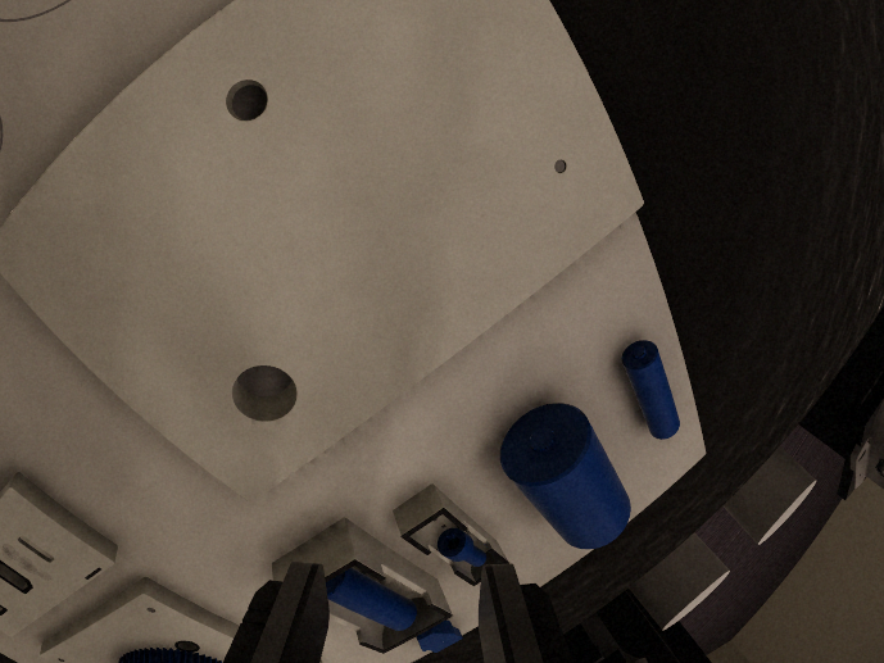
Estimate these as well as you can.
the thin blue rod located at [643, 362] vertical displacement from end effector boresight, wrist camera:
up 1.6 in
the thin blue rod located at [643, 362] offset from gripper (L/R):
right 3.3 in
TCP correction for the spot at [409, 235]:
right 0.1 in, up 3.3 in
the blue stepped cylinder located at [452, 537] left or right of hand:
right
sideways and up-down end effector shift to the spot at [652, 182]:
right 3.4 in, up 4.1 in
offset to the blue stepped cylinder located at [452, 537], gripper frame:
right 0.7 in, down 1.2 in, forward 2.8 in
